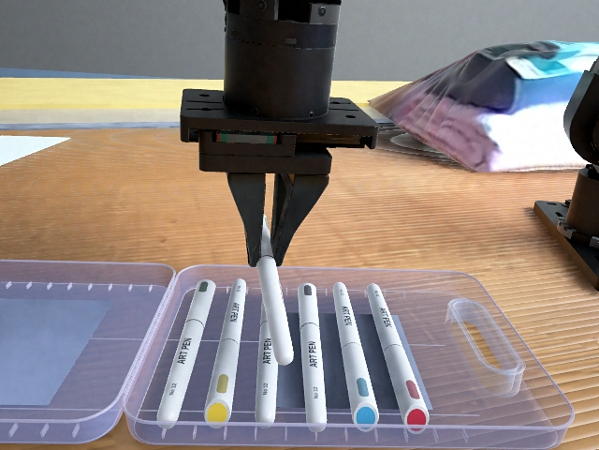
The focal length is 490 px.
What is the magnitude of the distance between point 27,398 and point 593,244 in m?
0.442

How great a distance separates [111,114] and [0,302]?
73.1 centimetres

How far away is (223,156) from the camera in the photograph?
0.242 meters

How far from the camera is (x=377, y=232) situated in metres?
0.473

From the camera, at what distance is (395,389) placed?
0.254m

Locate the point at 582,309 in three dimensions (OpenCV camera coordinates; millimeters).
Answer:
(204, 61, 355)

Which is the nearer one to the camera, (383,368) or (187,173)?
(383,368)

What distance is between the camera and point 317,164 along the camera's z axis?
0.253m

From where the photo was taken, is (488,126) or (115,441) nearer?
(115,441)

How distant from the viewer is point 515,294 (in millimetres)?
371

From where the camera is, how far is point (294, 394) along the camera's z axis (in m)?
0.259

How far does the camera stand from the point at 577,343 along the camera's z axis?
316mm

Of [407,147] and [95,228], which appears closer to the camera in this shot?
[95,228]

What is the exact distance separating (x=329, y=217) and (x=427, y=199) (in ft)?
0.455

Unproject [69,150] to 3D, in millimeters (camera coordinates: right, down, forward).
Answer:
(-336, -109, 720)

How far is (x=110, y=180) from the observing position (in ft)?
1.952

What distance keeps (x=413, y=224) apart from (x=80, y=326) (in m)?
0.322
